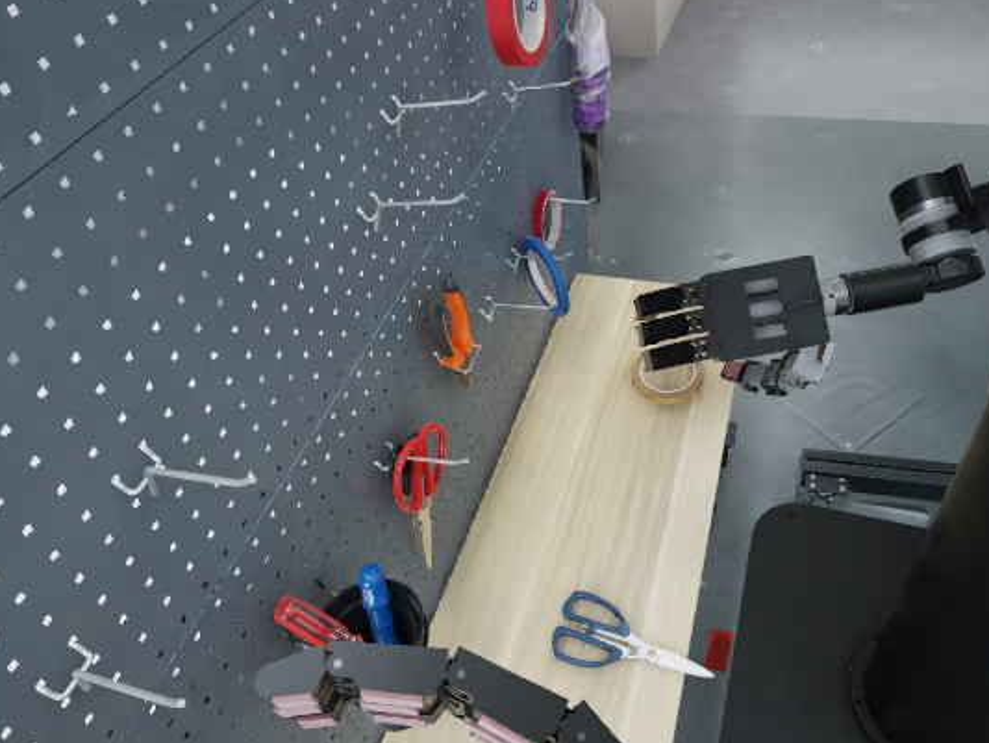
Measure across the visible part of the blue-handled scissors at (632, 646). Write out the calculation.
True span ~ 14.6 cm
Edges: (584, 630), (712, 672)
Span in the image = sqrt((712 - 584)**2 + (672 - 630)**2) = 135 px
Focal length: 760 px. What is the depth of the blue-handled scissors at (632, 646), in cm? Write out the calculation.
Depth = focal length * true span / span in the image = 760 * 14.6 / 135 = 82.2 cm
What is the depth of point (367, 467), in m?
0.725
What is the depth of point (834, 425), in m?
1.798
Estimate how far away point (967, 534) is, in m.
0.666
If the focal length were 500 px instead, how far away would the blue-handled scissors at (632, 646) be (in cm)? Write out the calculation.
Depth = focal length * true span / span in the image = 500 * 14.6 / 135 = 54.1 cm
